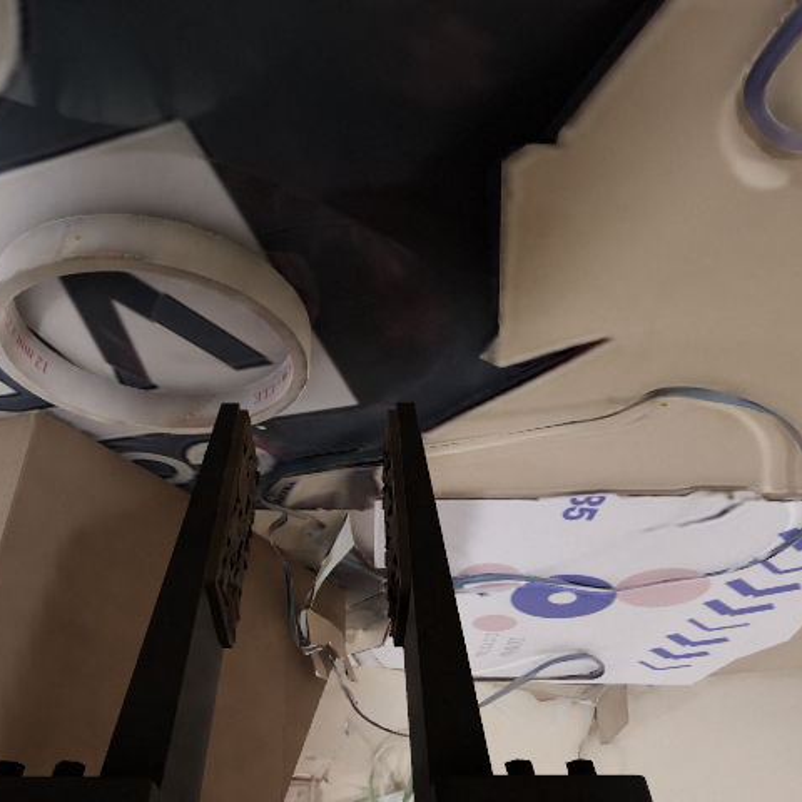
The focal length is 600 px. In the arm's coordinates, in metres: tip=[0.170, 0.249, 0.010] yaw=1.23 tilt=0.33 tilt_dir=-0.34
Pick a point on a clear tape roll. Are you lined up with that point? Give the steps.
Clear tape roll: at (81, 393)
Where the gripper would land: (323, 313)
Offset right in the picture ~ -0.075 m
Offset up in the picture ~ -0.028 m
Picture right, in the arm's axes = (cos(yaw), sin(yaw)) = (cos(1.23), sin(1.23)) = (0.334, 0.942)
Picture up, in the arm's axes = (-sin(yaw), cos(yaw)) = (-0.942, 0.334)
Move = offset right * picture right + offset up * picture up = -0.075 * (0.334, 0.942) + (-0.028) * (-0.942, 0.334) = (0.001, -0.080) m
Target = tip + move = (0.170, 0.249) + (0.001, -0.080) = (0.171, 0.169) m
Length of the move = sqrt(0.001**2 + (-0.080)**2) = 0.080 m
Lined up (within 0.02 m)? 0.080 >= 0.02, so no
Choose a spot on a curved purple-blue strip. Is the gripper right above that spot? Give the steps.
Curved purple-blue strip: at (791, 139)
Where the gripper would land: (323, 313)
Offset right in the picture ~ 0.085 m
Offset up in the picture ~ 0.063 m
Picture right, in the arm's axes = (cos(yaw), sin(yaw)) = (cos(1.23), sin(1.23)) = (0.334, 0.942)
Picture up, in the arm's axes = (-sin(yaw), cos(yaw)) = (-0.942, 0.334)
Move = offset right * picture right + offset up * picture up = 0.085 * (0.334, 0.942) + 0.063 * (-0.942, 0.334) = (-0.031, 0.101) m
Target = tip + move = (0.170, 0.249) + (-0.031, 0.101) = (0.139, 0.350) m
Length of the move = sqrt((-0.031)**2 + 0.101**2) = 0.106 m
Lined up (within 0.02 m)? 0.106 >= 0.02, so no
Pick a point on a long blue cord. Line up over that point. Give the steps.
Long blue cord: at (473, 582)
Where the gripper would land: (323, 313)
Offset right in the picture ~ 0.073 m
Offset up in the picture ~ -0.193 m
Picture right, in the arm's axes = (cos(yaw), sin(yaw)) = (cos(1.23), sin(1.23)) = (0.334, 0.942)
Picture up, in the arm's axes = (-sin(yaw), cos(yaw)) = (-0.942, 0.334)
Move = offset right * picture right + offset up * picture up = 0.073 * (0.334, 0.942) + (-0.193) * (-0.942, 0.334) = (0.206, 0.004) m
Target = tip + move = (0.170, 0.249) + (0.206, 0.004) = (0.376, 0.253) m
Length of the move = sqrt(0.206**2 + 0.004**2) = 0.206 m
Lined up to begin with (within 0.02 m)? 0.206 >= 0.02, so no
